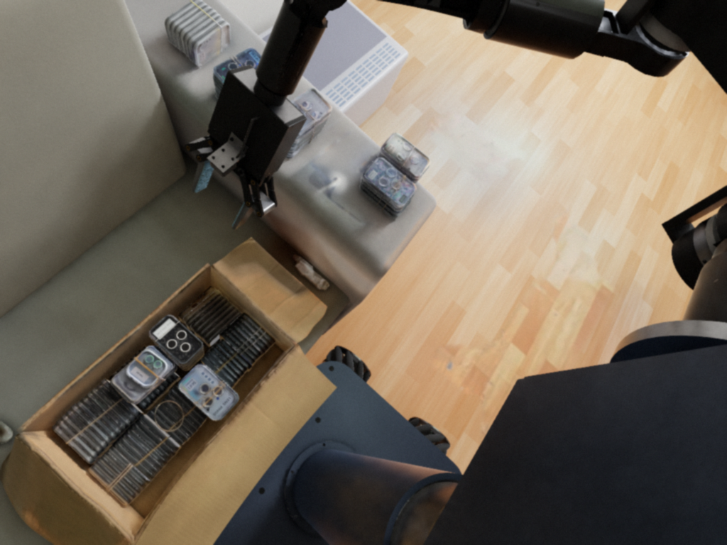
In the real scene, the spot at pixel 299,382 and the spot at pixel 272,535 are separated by 39.4 cm, point to point.
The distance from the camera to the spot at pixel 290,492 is 93.8 cm.
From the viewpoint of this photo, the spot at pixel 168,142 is 83.9 cm away.
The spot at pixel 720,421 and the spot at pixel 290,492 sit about 88.9 cm from each other.
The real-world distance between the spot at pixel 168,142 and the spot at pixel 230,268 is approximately 28.4 cm.
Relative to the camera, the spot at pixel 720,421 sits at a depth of 22.2 cm.
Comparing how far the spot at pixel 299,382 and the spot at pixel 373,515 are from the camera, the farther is the spot at pixel 299,382.
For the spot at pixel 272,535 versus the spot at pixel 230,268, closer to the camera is the spot at pixel 230,268.
